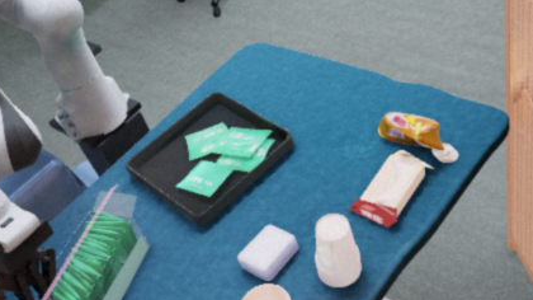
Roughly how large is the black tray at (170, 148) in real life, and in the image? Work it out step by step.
Real size ≈ 28.8 cm
Edge pixels: (161, 198), (256, 112)
Size in pixels = √((256 − 161)² + (198 − 112)²) = 128 px
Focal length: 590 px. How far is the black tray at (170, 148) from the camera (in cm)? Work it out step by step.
Depth = focal length × real size ÷ size in pixels = 590 × 28.8 ÷ 128 = 132.8 cm
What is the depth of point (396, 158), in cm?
109.6
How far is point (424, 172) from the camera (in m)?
1.073
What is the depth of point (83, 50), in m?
1.364
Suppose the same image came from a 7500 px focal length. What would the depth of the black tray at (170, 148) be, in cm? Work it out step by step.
Depth = focal length × real size ÷ size in pixels = 7500 × 28.8 ÷ 128 = 1687.5 cm
